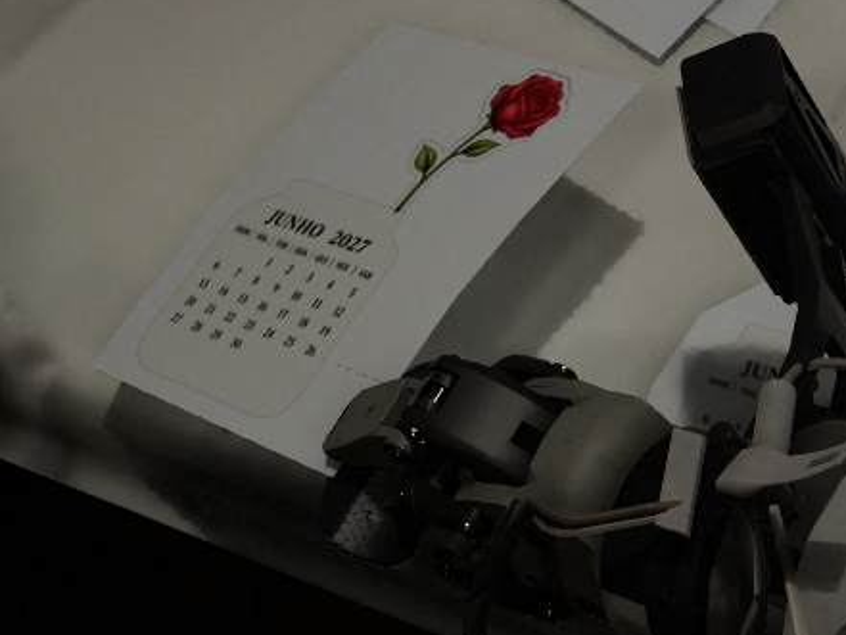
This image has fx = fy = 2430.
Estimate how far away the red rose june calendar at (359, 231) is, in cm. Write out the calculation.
Actual size ≈ 14.9 cm
Edges: (209, 421), (504, 50)
Apparent size = √((504 − 209)² + (421 − 50)²) = 474 px
Distance = focal length × actual size / apparent size = 2430 × 14.9 / 474 = 76.4 cm
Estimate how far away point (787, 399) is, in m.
0.551
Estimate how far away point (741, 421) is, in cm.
73.8
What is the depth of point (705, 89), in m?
0.610
